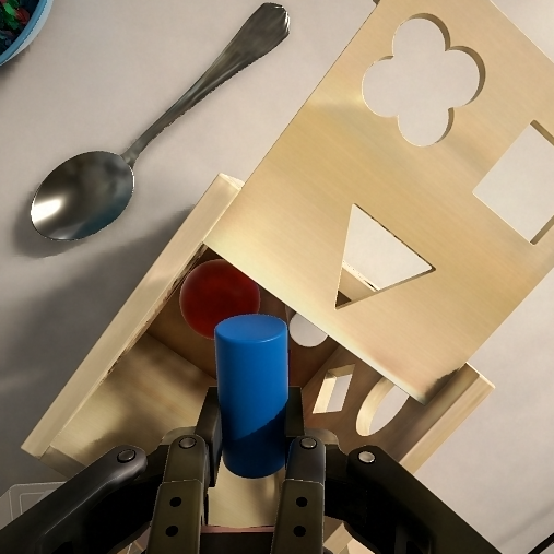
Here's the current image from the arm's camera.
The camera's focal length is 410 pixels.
camera to the long blue cylinder at pixel <260, 397> distance pls
=> Approximately 15.5 cm.
what depth is the blue bowl at pixel <38, 13> at
=> Approximately 20.3 cm.
Depth estimate for the metal spoon at pixel <65, 199>, please.
=> Approximately 27.3 cm.
what depth is the surface at <296, 213> at
=> Approximately 16.2 cm.
How much distance lies between the surface at <31, 376> and the surface at <296, 213>, point to point?
=> Approximately 26.5 cm.
Compared with the surface at <31, 376>, is the surface at <195, 457> farther from the camera?
=> No.
Depth reading at the surface at <345, 257>?
=> Approximately 30.0 cm.
